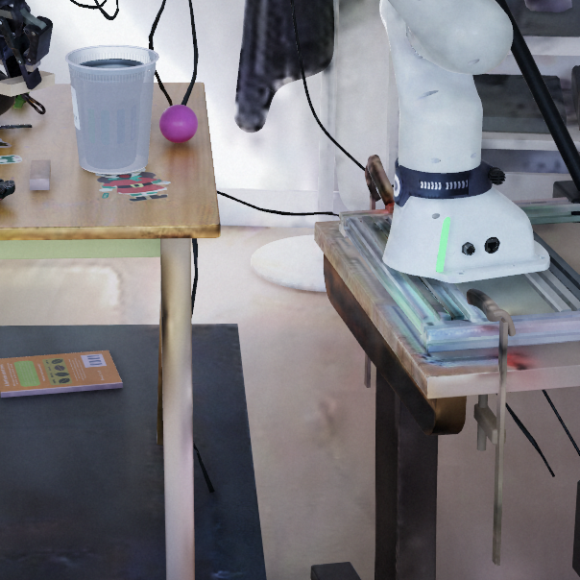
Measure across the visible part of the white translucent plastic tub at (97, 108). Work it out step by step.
Real size ≈ 9.6 cm
Opposite edges: (72, 109), (151, 109)
Size in the image = 151 - 72 = 79 px
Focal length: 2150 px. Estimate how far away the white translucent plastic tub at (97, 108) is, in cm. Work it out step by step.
Depth = focal length * real size / size in the image = 2150 * 9.6 / 79 = 261.3 cm
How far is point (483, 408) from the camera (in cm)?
277.5
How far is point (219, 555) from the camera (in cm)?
284.1
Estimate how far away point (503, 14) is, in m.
2.72
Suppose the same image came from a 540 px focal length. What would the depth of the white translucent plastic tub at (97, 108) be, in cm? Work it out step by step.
Depth = focal length * real size / size in the image = 540 * 9.6 / 79 = 65.6 cm
